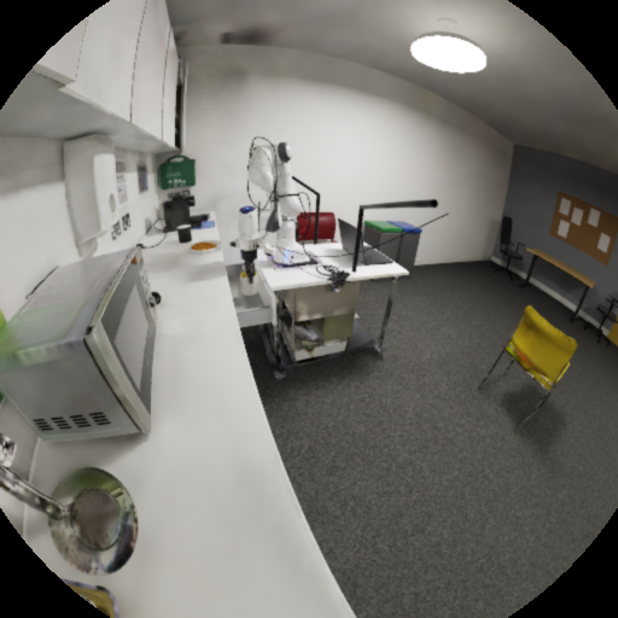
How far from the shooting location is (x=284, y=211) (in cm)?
128.4

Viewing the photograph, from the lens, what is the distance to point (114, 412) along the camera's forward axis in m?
0.328

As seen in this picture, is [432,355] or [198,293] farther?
[432,355]

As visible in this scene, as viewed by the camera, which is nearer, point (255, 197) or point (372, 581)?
point (372, 581)

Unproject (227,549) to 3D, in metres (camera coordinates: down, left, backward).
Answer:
(0.357, 0.121, -0.240)

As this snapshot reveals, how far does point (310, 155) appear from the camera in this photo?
239.2cm

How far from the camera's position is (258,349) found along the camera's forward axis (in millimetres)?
1969

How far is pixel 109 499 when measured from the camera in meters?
0.250

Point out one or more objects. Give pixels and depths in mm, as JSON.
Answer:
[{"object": "wall cabinet door", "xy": [133, 122], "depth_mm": 506}, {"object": "silver microwave", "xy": [99, 377], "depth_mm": 288}, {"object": "paper towel dispenser", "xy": [85, 169], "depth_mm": 514}, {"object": "black coffee machine", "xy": [182, 211], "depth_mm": 1608}]

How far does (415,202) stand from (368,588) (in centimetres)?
154.5

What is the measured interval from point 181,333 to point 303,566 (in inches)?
25.49

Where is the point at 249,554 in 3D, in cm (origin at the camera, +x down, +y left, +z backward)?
(36.0, 8.7, -23.8)

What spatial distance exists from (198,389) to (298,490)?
0.932m

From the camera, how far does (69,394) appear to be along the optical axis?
269 millimetres

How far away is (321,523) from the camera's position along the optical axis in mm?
898

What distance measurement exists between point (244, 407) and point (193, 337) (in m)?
0.291

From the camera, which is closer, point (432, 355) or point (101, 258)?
point (101, 258)

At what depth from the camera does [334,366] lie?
1.851m
